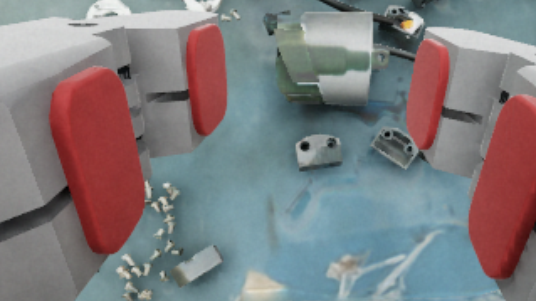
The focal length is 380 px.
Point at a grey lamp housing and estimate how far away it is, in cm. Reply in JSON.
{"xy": [321, 61], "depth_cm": 17.4}
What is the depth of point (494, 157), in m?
0.07
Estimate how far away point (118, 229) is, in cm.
6.9
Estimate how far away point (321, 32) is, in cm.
17.1
